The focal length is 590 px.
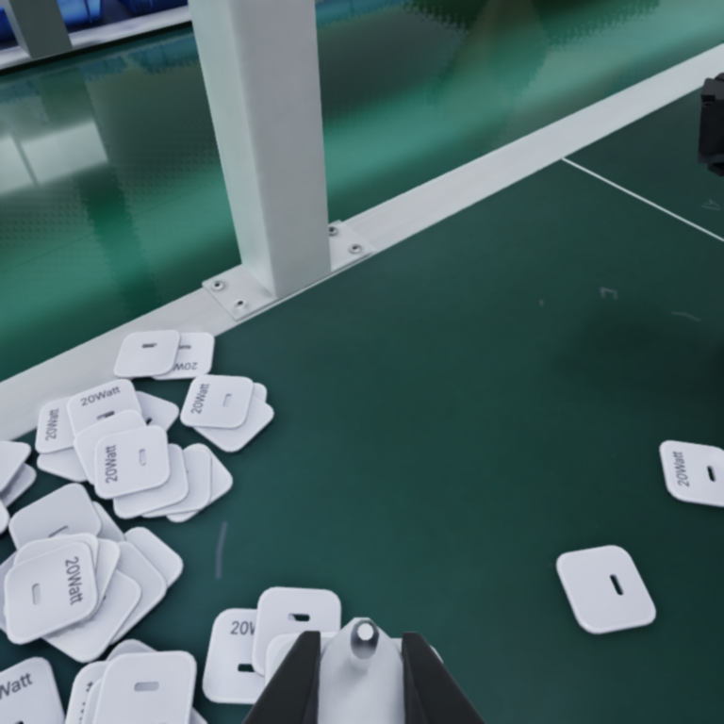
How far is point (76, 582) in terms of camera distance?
21.8 centimetres

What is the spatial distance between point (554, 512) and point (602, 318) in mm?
131

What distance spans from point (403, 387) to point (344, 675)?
0.684 feet

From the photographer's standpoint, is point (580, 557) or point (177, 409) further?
point (177, 409)

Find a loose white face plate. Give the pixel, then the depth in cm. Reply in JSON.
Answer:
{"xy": [677, 466], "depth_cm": 26.5}

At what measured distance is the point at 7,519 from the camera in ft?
0.798

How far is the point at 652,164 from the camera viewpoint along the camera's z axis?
44.0 cm

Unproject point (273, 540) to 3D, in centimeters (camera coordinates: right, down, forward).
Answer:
(-3.7, 7.4, 24.3)

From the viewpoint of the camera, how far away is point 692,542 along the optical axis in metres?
0.244

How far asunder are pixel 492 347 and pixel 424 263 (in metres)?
0.077

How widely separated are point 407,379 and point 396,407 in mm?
19

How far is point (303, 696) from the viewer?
75mm

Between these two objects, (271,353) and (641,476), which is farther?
(271,353)

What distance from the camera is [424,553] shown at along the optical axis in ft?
0.786

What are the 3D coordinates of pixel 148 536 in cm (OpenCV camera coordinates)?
(-8.8, 7.2, 24.1)

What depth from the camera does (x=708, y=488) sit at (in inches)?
10.15

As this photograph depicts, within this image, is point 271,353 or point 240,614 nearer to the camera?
point 240,614

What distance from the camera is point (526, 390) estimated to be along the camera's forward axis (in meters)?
0.296
